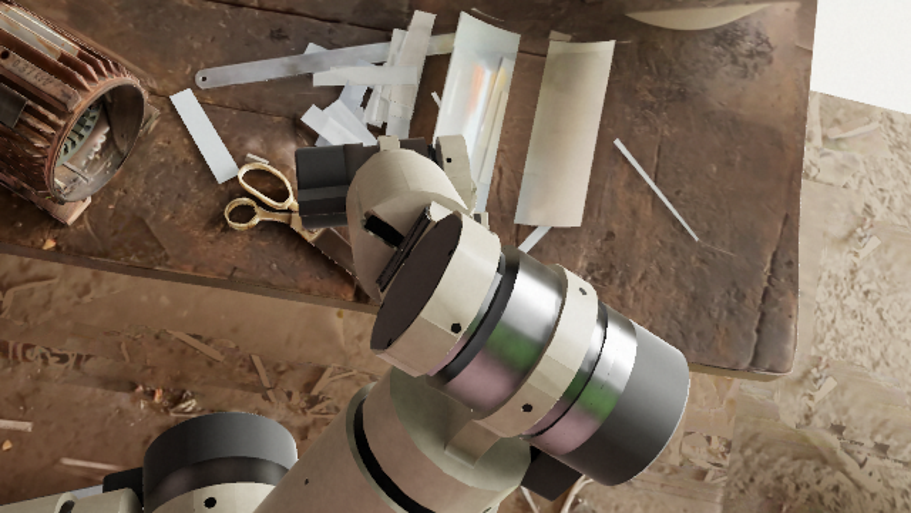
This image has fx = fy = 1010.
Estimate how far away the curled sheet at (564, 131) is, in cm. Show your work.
Physical span ≈ 7.4 cm
Edges: (532, 125), (596, 137)
Span in pixels = √((596 − 532)² + (137 − 125)²) = 65 px
Distance = focal length × physical span ÷ span in pixels = 1010 × 7.4 ÷ 65 = 115.0 cm
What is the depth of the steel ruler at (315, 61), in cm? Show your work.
Physical span ≈ 21.6 cm
Edges: (195, 80), (388, 51)
Span in pixels = √((388 − 195)² + (80 − 51)²) = 195 px
Distance = focal length × physical span ÷ span in pixels = 1010 × 21.6 ÷ 195 = 111.9 cm
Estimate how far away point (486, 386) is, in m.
0.451
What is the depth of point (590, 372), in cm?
45.7
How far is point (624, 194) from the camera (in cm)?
110.5
